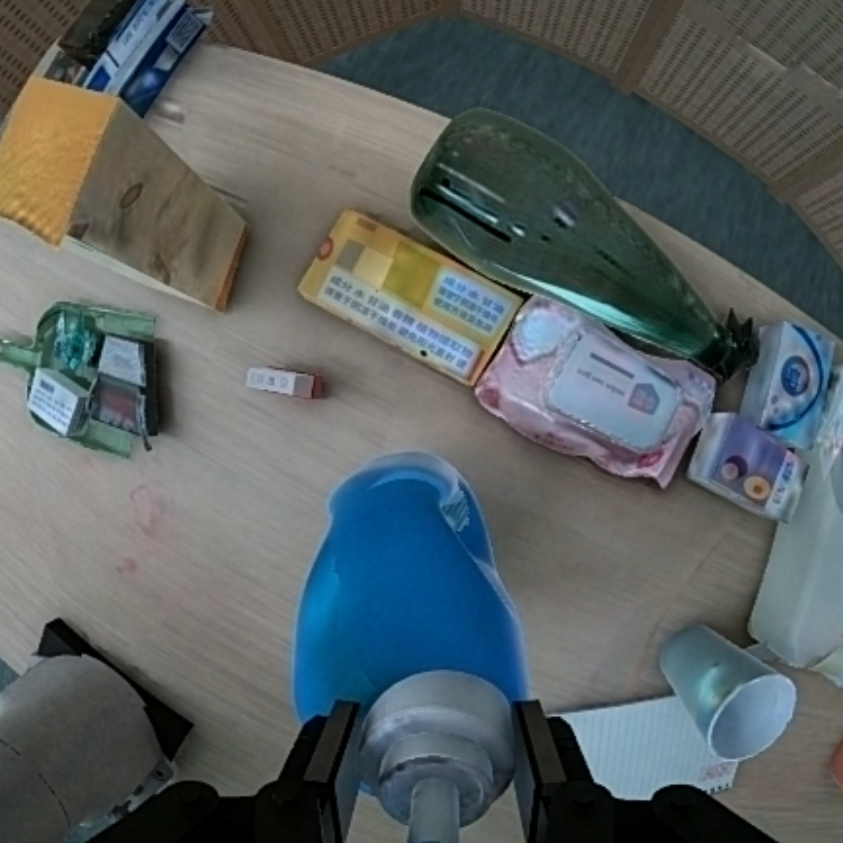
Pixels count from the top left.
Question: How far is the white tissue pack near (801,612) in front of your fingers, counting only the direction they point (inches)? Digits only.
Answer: 8.0

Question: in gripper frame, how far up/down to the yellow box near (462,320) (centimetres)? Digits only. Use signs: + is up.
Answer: 14.5

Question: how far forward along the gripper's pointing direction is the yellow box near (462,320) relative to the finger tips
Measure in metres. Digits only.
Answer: 0.248

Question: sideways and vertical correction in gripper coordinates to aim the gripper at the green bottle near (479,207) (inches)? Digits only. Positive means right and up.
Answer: (0.9, 8.0)

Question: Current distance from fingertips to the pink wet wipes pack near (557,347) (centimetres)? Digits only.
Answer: 28.3

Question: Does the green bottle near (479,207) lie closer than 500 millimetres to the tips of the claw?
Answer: Yes.

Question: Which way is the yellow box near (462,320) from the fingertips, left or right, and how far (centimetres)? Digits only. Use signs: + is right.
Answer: 1.6

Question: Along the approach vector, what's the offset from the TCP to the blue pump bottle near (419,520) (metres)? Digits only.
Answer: 0.033

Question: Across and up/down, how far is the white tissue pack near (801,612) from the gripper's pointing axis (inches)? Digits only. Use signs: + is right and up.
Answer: (11.0, -3.2)

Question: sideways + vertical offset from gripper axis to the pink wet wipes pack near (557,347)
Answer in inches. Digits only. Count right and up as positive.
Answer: (3.2, 4.9)

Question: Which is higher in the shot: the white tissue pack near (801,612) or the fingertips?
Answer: The white tissue pack near (801,612).

